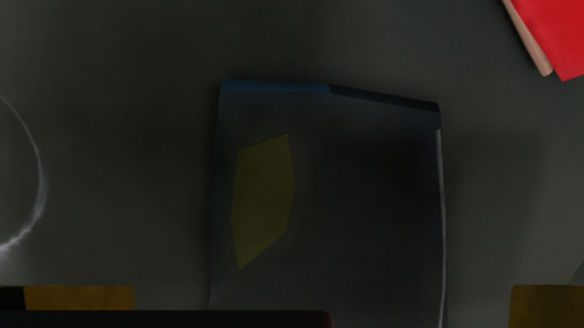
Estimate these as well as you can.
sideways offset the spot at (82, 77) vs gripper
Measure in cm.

Left: 6.5 centimeters

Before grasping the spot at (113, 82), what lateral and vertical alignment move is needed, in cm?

Left: 5.7 centimeters / up: 5.3 centimeters

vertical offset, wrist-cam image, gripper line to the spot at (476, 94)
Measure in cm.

Up: 5.0 centimeters

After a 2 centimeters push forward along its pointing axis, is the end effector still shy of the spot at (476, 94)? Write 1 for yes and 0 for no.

1

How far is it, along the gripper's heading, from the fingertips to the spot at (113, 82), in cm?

3.2 centimeters

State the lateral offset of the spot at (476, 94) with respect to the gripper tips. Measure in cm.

Right: 4.3 centimeters

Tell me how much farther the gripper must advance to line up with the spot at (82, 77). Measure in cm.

3.1 centimeters

